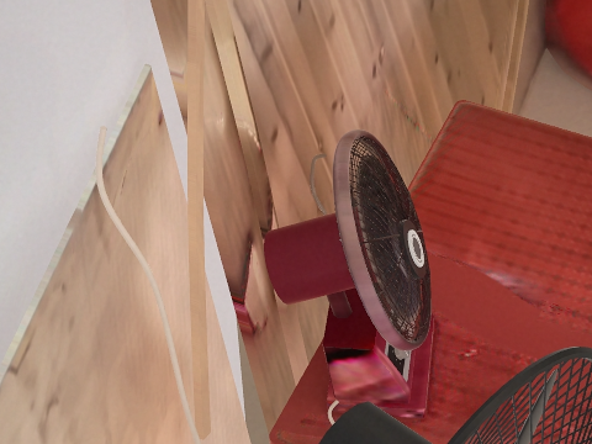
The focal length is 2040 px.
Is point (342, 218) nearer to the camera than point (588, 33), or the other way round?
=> Point (342, 218)
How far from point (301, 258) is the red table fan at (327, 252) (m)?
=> 0.04 m
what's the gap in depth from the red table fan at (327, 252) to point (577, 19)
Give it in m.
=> 1.53 m
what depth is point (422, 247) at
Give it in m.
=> 2.72 m
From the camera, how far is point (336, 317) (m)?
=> 2.79 m
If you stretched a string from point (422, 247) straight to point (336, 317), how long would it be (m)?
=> 0.17 m
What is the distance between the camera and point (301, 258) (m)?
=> 2.67 m
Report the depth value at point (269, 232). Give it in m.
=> 2.72 m
